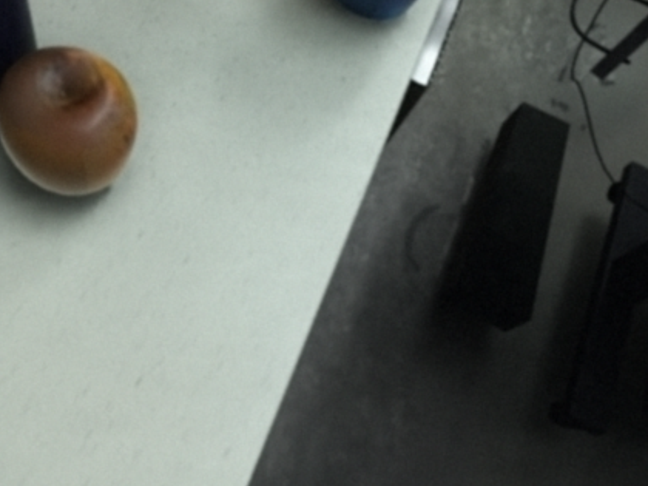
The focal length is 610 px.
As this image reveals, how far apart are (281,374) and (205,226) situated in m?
0.07

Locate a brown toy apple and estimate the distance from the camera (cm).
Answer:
(50, 116), 22.0 cm

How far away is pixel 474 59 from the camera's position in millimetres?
1638

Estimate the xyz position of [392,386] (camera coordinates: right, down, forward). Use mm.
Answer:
(112, 273, 1222)

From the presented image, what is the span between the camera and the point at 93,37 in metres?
0.30

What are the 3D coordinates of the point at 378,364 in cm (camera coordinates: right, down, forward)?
(8.8, 23.5, 123.1)

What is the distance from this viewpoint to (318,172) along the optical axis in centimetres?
31.1

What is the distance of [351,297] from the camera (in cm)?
127.2

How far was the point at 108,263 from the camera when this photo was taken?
25.9cm

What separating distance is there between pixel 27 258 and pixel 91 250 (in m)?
0.03

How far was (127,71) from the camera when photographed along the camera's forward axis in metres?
0.30

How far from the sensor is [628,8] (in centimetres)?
186.8

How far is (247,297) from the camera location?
0.27m
